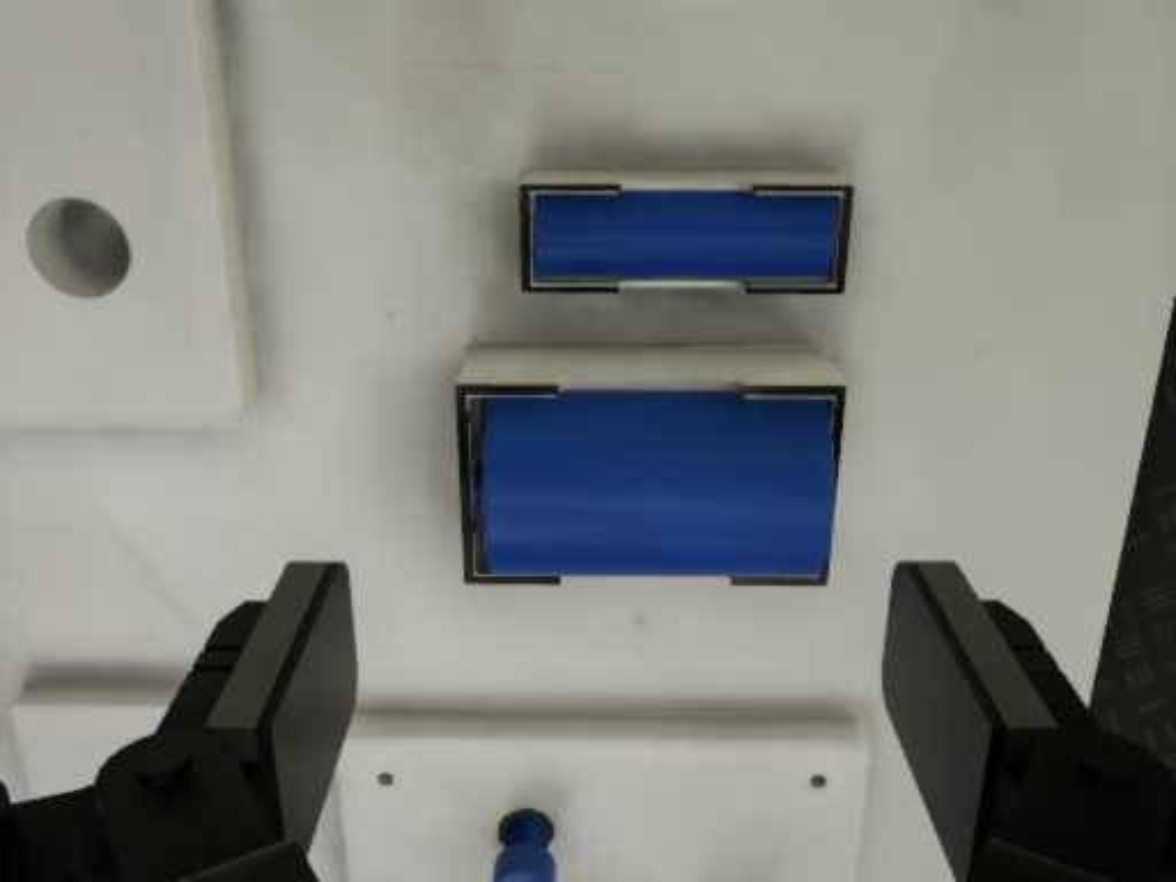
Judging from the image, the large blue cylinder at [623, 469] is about 5.9 centimeters long.
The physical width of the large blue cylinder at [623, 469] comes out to 3.2 centimeters.
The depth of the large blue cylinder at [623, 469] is 18.9 centimeters.
